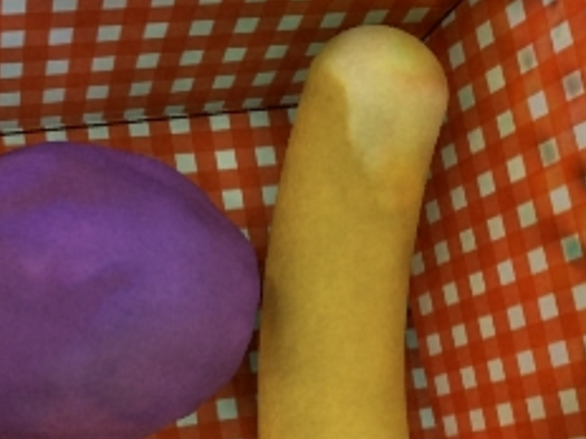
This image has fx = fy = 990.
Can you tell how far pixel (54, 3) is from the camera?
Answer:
8.2 inches.
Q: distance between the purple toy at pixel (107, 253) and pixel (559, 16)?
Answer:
4.3 inches.
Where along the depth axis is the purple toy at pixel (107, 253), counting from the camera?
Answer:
7.3 inches.
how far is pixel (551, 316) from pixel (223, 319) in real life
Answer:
3.0 inches.
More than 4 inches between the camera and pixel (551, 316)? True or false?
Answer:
True.
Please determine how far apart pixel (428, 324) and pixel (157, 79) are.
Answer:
3.7 inches.
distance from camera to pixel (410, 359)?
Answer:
10.4 inches.
